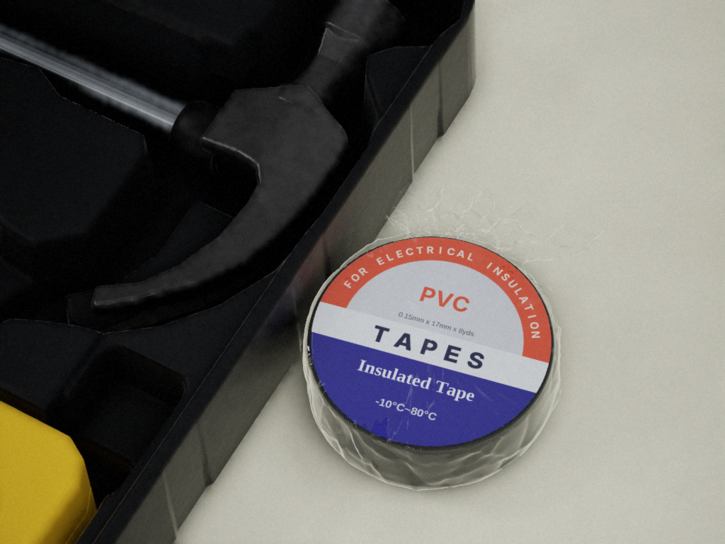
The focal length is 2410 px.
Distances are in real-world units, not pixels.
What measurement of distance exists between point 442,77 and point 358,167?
0.04 metres

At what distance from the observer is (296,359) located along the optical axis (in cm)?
51.6

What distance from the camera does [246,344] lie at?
0.48 meters

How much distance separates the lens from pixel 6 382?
0.48m

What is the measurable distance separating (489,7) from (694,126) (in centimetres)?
5.7

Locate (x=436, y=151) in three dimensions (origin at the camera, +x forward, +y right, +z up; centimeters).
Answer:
(54.3, 1.7, 2.7)

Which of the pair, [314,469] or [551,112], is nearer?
[314,469]

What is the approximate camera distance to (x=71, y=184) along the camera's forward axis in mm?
506

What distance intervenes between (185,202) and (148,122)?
0.02m

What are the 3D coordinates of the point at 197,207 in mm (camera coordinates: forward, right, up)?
(518, -36, 14)

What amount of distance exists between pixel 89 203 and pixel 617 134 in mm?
123

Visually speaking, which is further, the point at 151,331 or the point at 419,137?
the point at 419,137

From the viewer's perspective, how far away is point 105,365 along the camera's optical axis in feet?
1.60

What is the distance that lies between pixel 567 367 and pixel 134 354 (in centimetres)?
9.4

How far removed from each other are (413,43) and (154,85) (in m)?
0.06

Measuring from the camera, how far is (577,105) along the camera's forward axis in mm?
549

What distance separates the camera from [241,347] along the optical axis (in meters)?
0.48

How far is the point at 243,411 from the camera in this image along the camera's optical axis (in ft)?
1.63

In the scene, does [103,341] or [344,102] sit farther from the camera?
[344,102]

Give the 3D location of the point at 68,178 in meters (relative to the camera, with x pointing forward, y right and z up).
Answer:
(0.507, -0.062, 0.020)

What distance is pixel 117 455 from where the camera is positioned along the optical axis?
1.602ft
